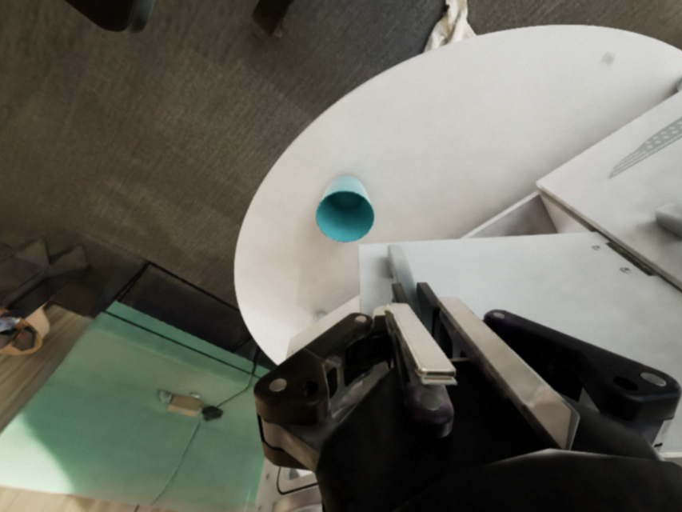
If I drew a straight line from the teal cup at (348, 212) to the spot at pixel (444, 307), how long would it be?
331 mm

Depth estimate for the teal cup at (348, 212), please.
427 mm

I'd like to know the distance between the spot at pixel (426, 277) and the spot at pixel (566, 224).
234 mm

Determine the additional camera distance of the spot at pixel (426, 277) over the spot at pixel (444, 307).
108 mm

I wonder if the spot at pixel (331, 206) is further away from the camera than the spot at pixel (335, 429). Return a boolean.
true

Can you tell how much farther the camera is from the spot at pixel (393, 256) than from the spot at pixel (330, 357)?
106 mm

